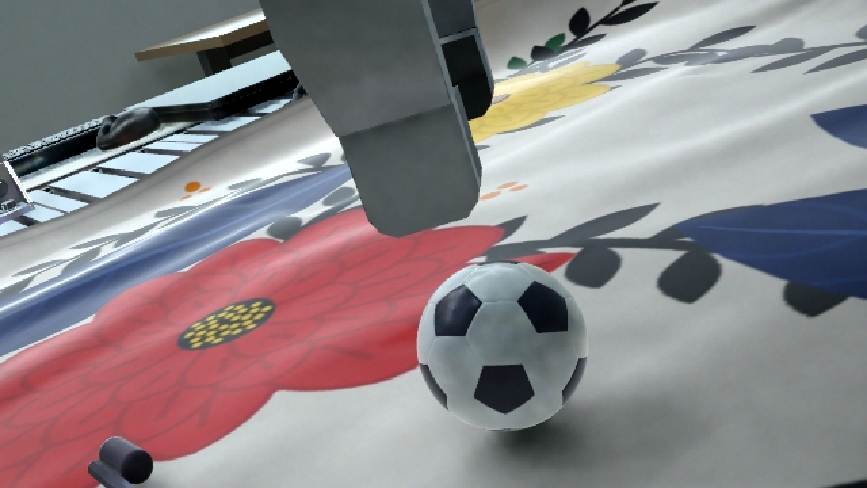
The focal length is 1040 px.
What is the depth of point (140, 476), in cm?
23.8
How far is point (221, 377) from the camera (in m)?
0.30
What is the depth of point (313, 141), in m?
0.61
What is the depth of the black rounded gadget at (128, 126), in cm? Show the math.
Physical span: about 5.5 cm
Opposite edges: (97, 136), (159, 117)
Apparent span = sqrt((159 - 97)^2 + (136 - 117)^2) = 65 px
Depth = focal length * physical span / apparent span = 1040 * 5.5 / 65 = 88.0 cm
